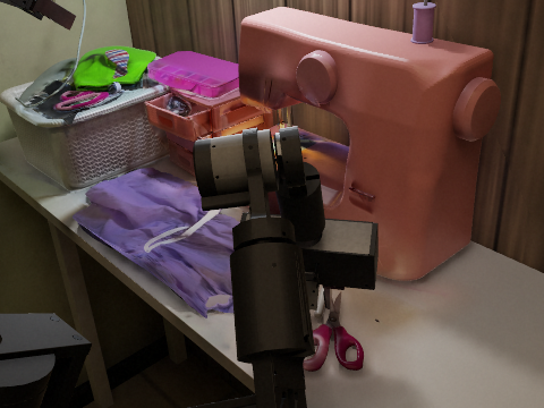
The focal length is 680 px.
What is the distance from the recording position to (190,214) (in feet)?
3.65

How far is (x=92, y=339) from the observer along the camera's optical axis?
1737mm

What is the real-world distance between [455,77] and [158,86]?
616 millimetres

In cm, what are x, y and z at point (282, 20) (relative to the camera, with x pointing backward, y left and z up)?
(-103.3, -1.6, 27.9)

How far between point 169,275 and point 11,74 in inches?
28.27

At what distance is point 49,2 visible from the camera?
3.342 feet

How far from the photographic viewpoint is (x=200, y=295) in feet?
3.08

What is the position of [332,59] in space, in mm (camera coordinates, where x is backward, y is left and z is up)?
(-936, -83, 199)

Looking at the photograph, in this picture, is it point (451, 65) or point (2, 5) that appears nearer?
point (451, 65)

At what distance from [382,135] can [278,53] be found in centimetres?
23.0

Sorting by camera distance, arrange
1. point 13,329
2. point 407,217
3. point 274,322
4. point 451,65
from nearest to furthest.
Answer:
point 13,329 → point 274,322 → point 451,65 → point 407,217

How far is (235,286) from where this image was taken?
1.928 feet

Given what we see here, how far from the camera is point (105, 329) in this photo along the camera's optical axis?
6.068 ft

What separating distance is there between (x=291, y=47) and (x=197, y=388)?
121.3 centimetres

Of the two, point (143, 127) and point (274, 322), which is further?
point (143, 127)

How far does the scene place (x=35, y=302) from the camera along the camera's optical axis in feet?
5.45

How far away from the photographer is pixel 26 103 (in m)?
1.27
